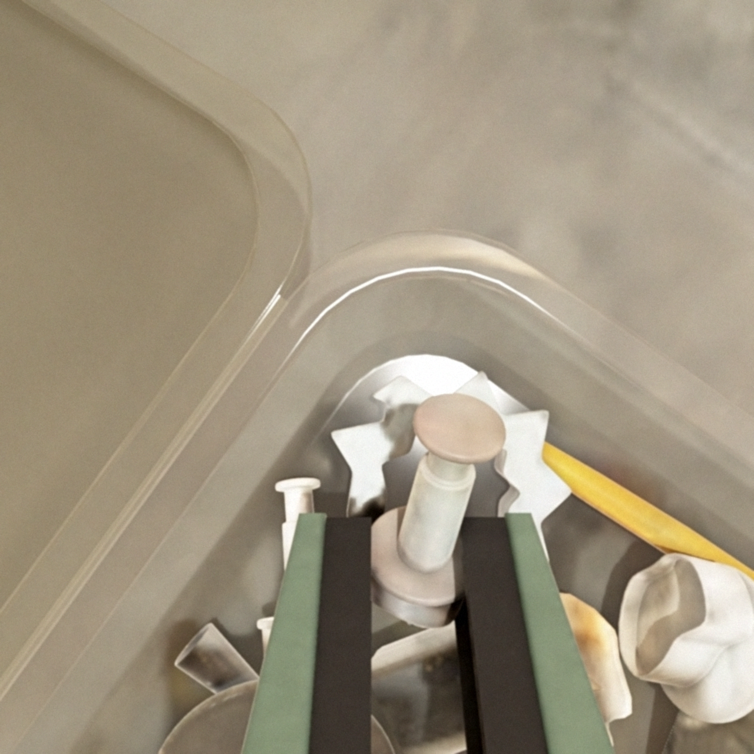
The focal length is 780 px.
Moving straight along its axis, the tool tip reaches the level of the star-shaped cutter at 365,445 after 0.039 metres.
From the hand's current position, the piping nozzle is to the left.
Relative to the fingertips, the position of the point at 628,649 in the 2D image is lower.
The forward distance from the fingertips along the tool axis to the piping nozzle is 0.013 metres.
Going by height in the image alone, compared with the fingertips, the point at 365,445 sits higher.
